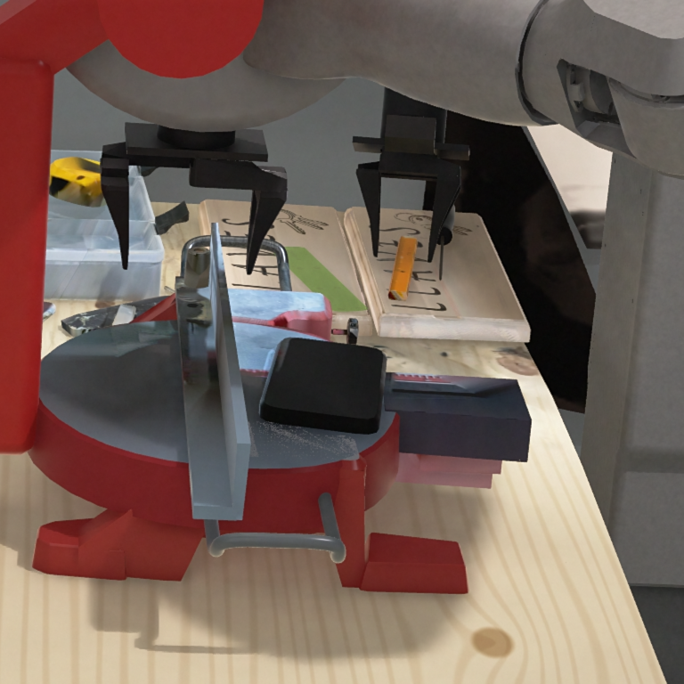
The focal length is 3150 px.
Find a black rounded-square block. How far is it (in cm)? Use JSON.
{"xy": [352, 385], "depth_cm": 228.8}
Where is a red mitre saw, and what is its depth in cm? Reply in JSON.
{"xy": [139, 436], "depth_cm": 220.0}
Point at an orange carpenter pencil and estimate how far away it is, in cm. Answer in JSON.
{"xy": [399, 276], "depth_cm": 273.7}
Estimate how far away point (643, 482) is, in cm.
261.2
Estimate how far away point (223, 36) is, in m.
1.971
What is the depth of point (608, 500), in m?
2.633
